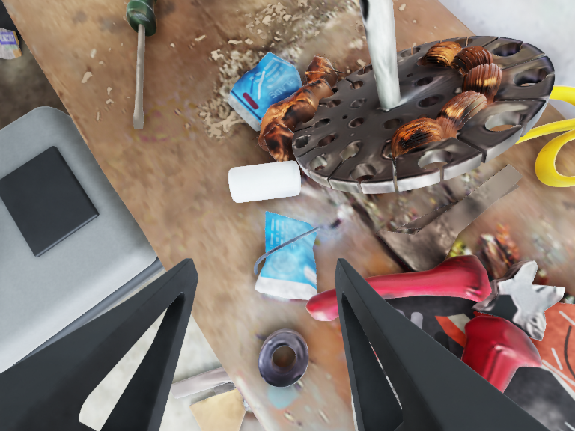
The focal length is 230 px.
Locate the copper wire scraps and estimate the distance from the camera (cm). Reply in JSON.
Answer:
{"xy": [288, 115], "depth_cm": 18.0}

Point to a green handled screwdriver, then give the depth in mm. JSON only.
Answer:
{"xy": [144, 19], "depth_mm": 199}

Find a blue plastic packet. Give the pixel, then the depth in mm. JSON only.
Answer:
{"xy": [277, 272], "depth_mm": 172}

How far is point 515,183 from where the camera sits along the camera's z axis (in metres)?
0.186

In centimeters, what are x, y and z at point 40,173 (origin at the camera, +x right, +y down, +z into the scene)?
(-54.0, -9.2, 49.5)

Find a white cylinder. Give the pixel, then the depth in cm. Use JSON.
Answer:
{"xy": [250, 187], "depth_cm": 16.5}

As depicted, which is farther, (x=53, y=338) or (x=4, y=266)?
(x=53, y=338)

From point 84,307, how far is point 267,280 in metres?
0.548

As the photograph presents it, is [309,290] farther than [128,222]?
No

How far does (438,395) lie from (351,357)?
0.047 meters

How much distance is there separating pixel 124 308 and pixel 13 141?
2.469 ft

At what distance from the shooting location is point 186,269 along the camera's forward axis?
99mm

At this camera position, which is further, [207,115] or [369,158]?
[207,115]

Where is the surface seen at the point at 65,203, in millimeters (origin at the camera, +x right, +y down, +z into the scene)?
(-474, -26, 484)

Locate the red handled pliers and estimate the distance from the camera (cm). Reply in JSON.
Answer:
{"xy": [497, 355], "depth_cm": 14.0}

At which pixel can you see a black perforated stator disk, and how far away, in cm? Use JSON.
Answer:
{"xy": [400, 123], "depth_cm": 13.1}

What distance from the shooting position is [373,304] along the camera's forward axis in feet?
0.230

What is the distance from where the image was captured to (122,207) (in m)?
0.515

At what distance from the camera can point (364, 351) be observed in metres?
0.087

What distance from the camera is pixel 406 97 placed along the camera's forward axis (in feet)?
0.467

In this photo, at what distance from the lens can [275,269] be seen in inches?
6.80

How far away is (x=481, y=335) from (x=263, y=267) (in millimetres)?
154

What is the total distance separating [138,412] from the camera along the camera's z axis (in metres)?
0.077
